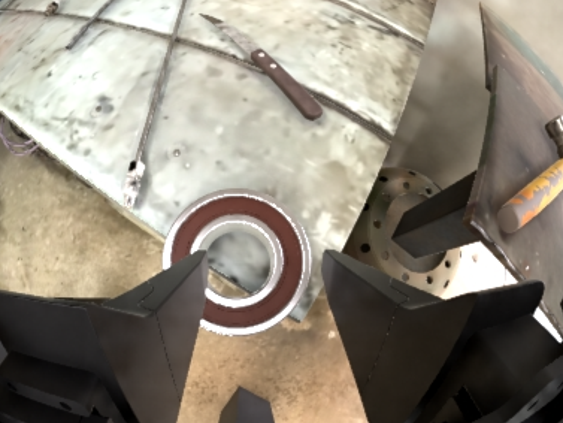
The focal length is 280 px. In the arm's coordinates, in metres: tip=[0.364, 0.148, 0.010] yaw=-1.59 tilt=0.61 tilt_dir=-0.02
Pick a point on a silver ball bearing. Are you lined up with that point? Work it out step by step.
Silver ball bearing: at (212, 210)
Spot straight below the gripper: (256, 276)
Error right in the image ≈ -0.031 m
Error up in the image ≈ 0.044 m
Image right, in the arm's axes = (cos(yaw), sin(yaw)) = (cos(-1.59), sin(-1.59)) = (-0.019, -1.000)
Image up, in the arm's axes = (-sin(yaw), cos(yaw)) = (1.000, -0.019)
Move = error right · image right + error up · image up = -0.031 · (-0.019, -1.000) + 0.044 · (1.000, -0.019) = (0.045, 0.030) m
Target = tip + move = (0.364, 0.148) + (0.045, 0.030) = (0.409, 0.178) m
Length of the move = √(0.045² + 0.030²) = 0.054 m
Lined up (within 0.02 m)? 0.054 ≥ 0.02, so no
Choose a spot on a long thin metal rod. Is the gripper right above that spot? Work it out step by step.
Long thin metal rod: at (135, 168)
Spot straight below the gripper: (256, 276)
Error right in the image ≈ -0.100 m
Error up in the image ≈ 0.085 m
Image right, in the arm's axes = (cos(yaw), sin(yaw)) = (cos(-1.59), sin(-1.59)) = (-0.019, -1.000)
Image up, in the arm's axes = (-sin(yaw), cos(yaw)) = (1.000, -0.019)
Move = error right · image right + error up · image up = -0.100 · (-0.019, -1.000) + 0.085 · (1.000, -0.019) = (0.087, 0.098) m
Target = tip + move = (0.364, 0.148) + (0.087, 0.098) = (0.451, 0.246) m
Length of the move = √(0.087² + 0.098²) = 0.131 m
Lined up (within 0.02 m)? 0.131 ≥ 0.02, so no
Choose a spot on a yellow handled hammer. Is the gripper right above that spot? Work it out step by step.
Yellow handled hammer: at (532, 196)
Spot straight below the gripper: (256, 276)
Error right in the image ≈ 0.213 m
Error up in the image ≈ 0.043 m
Image right, in the arm's axes = (cos(yaw), sin(yaw)) = (cos(-1.59), sin(-1.59)) = (-0.019, -1.000)
Image up, in the arm's axes = (-sin(yaw), cos(yaw)) = (1.000, -0.019)
Move = error right · image right + error up · image up = 0.213 · (-0.019, -1.000) + 0.043 · (1.000, -0.019) = (0.039, -0.214) m
Target = tip + move = (0.364, 0.148) + (0.039, -0.214) = (0.403, -0.066) m
Length of the move = √(0.039² + (-0.214)²) = 0.218 m
Lined up (within 0.02 m)? 0.218 ≥ 0.02, so no
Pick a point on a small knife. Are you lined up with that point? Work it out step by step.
Small knife: at (314, 109)
Spot straight below the gripper: (256, 276)
Error right in the image ≈ 0.052 m
Error up in the image ≈ 0.142 m
Image right, in the arm's axes = (cos(yaw), sin(yaw)) = (cos(-1.59), sin(-1.59)) = (-0.019, -1.000)
Image up, in the arm's axes = (-sin(yaw), cos(yaw)) = (1.000, -0.019)
Move = error right · image right + error up · image up = 0.052 · (-0.019, -1.000) + 0.142 · (1.000, -0.019) = (0.141, -0.055) m
Target = tip + move = (0.364, 0.148) + (0.141, -0.055) = (0.505, 0.093) m
Length of the move = √(0.141² + (-0.055)²) = 0.151 m
Lined up (within 0.02 m)? 0.151 ≥ 0.02, so no
